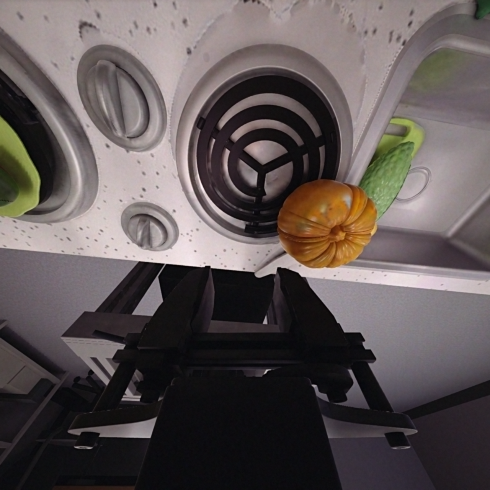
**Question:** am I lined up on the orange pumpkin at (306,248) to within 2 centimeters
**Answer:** Nope.

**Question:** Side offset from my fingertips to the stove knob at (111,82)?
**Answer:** 7.7 centimeters to the left.

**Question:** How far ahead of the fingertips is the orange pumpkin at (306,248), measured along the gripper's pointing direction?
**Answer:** 0.7 centimeters.

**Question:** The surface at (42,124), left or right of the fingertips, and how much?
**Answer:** 14.4 centimeters to the left.

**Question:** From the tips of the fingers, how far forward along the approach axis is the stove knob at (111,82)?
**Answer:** 5.5 centimeters.

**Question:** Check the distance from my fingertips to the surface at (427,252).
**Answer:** 26.5 centimeters.

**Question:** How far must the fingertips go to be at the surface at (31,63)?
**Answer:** 18.8 centimeters.

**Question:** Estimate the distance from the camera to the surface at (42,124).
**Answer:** 11.3 centimeters.

